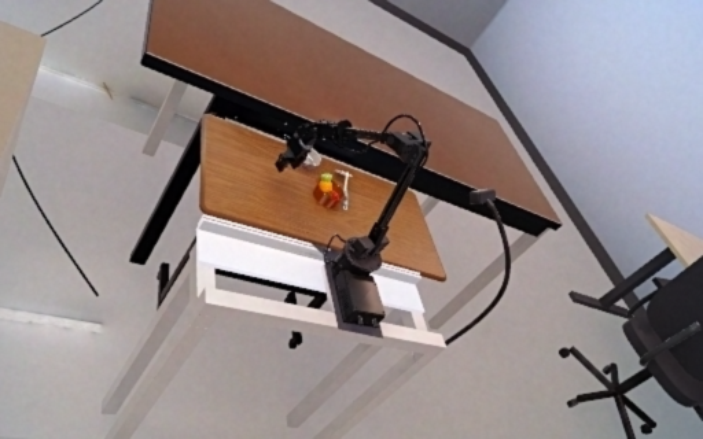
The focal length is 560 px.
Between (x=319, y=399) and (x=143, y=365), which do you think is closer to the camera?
(x=143, y=365)

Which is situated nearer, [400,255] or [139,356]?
[139,356]

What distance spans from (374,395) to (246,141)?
77.8cm

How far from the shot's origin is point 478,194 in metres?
1.20

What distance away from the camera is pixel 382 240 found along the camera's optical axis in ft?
4.27

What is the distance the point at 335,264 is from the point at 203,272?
0.30 m

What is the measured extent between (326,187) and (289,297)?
0.78 meters

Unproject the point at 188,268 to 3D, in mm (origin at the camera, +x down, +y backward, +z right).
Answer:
(106, -1213, -355)

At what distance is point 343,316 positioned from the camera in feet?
4.05

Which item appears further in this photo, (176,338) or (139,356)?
(139,356)

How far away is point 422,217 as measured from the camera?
180.2 centimetres

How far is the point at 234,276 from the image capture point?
181.2 cm

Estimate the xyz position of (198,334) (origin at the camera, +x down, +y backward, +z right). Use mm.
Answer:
(233, -1132, -312)

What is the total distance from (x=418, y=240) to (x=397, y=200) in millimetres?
486

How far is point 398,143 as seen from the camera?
1.15 m

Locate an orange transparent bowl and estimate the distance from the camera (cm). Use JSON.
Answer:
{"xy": [341, 194], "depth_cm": 156.8}

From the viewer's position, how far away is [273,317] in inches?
45.08

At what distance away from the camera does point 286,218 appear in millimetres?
1399
